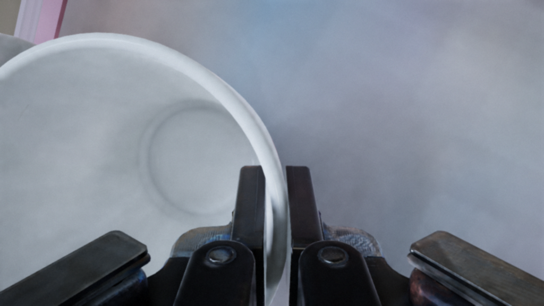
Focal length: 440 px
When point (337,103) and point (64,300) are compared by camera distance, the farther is point (337,103).
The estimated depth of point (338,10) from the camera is 0.20 m.
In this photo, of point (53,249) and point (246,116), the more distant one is point (53,249).
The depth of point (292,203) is 0.10 m.
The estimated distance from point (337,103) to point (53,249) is 0.13 m.
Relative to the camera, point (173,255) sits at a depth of 0.09 m.
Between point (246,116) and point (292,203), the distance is 0.02 m.
